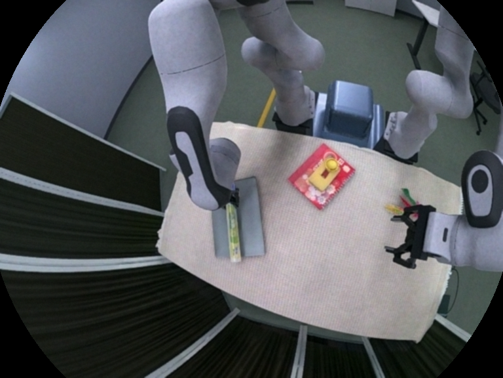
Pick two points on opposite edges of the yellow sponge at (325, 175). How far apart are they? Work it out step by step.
Real span ≈ 7.1 cm
Opposite edges: (317, 168), (332, 181)
Span in the image = √((332 - 317)² + (181 - 168)²) = 20 px
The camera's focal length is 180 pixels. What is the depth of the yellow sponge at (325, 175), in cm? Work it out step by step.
Depth = focal length · real span / span in the image = 180 · 7.1 / 20 = 63.9 cm
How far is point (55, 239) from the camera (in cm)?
42.3
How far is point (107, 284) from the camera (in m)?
0.533
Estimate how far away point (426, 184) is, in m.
0.507
